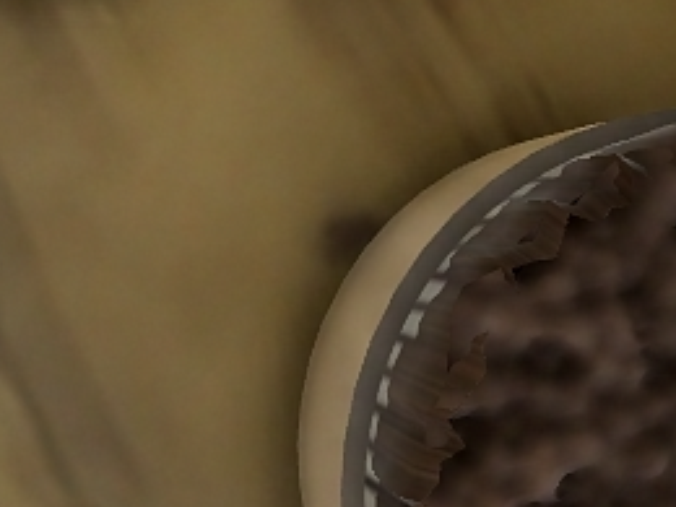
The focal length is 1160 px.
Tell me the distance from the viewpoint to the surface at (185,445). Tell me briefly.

Looks like 18 centimeters.

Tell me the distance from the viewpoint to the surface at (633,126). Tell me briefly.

Looks like 15 centimeters.

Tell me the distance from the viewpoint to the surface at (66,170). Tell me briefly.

Looks like 17 centimeters.

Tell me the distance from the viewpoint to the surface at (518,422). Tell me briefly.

Looks like 13 centimeters.

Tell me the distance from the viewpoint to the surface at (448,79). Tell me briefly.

Looks like 18 centimeters.

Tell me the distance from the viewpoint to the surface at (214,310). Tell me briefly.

Looks like 18 centimeters.

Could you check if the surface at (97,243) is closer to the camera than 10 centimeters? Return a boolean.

false

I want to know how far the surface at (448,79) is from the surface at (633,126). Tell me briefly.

About 4 centimeters apart.

